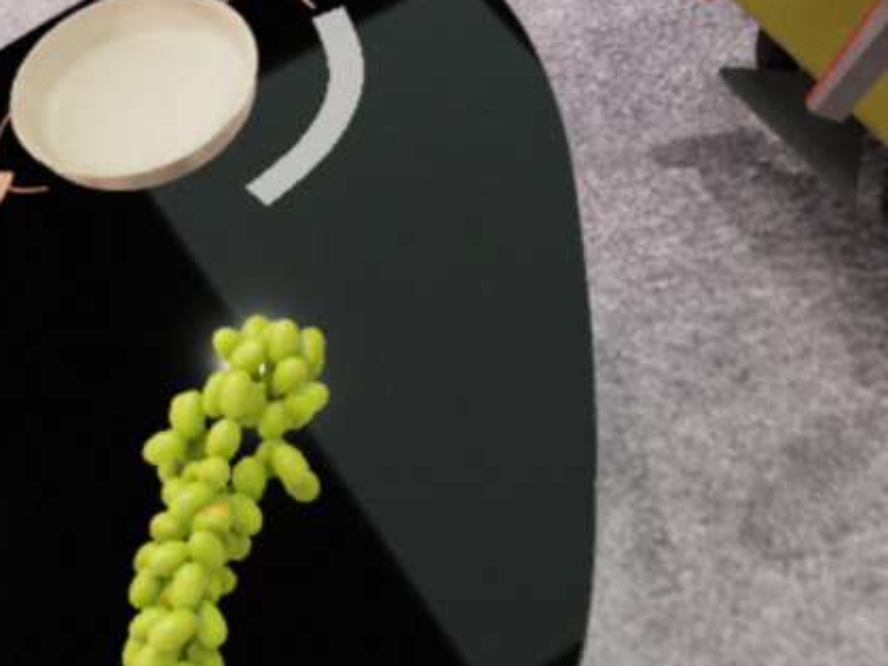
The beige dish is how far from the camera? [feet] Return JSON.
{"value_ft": 4.8}
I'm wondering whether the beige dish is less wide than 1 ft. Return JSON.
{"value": true}
